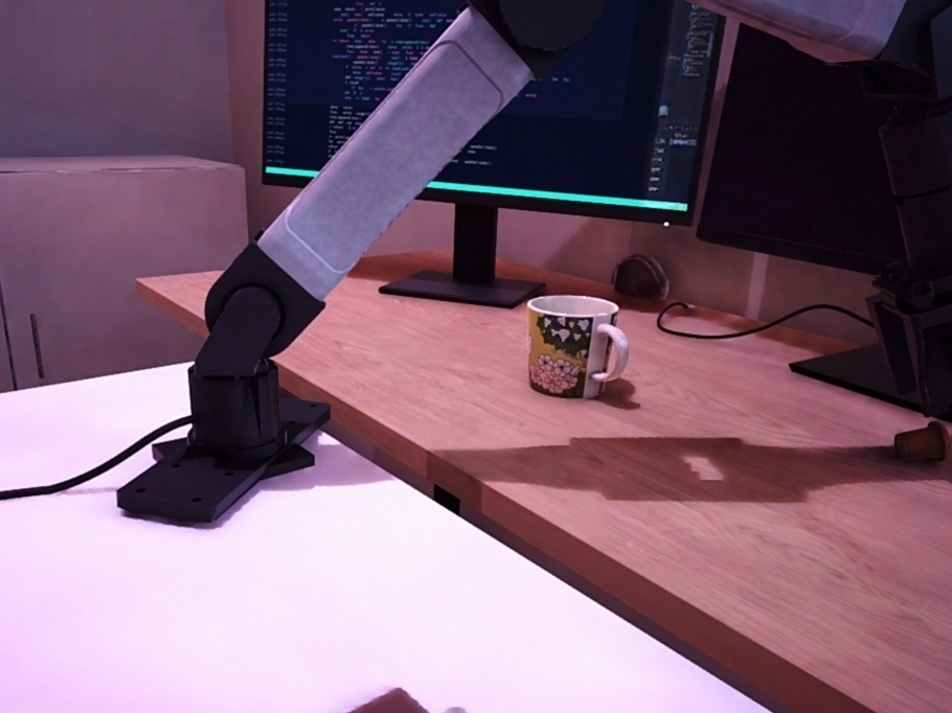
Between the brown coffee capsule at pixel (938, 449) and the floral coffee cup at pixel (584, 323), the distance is 11.2 in.
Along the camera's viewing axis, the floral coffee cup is 27.9 in out.
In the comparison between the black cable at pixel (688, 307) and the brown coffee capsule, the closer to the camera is the brown coffee capsule.
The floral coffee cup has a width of 3.7 in.
